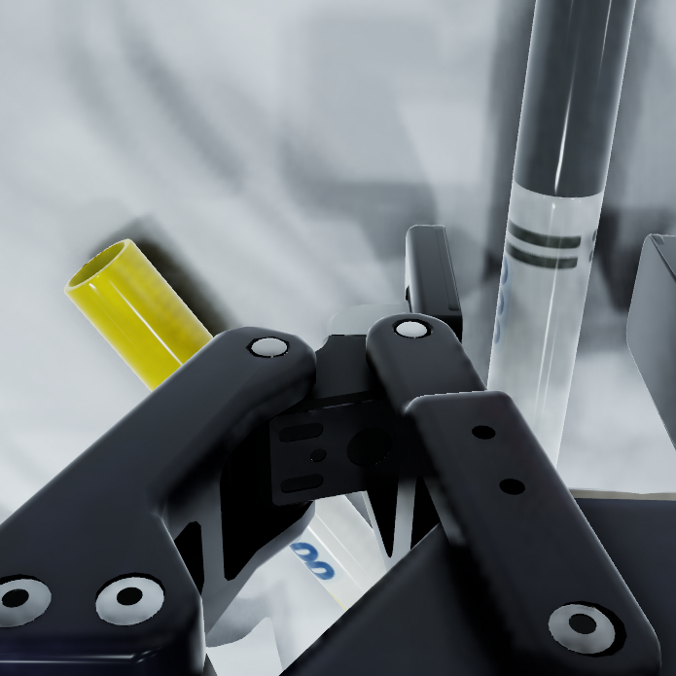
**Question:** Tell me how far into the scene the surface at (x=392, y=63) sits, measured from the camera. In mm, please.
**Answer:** 157 mm

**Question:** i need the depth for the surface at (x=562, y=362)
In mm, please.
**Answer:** 167 mm

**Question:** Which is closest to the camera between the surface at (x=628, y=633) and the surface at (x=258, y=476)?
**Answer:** the surface at (x=628, y=633)

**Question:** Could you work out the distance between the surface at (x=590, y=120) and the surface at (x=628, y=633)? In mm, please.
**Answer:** 92 mm

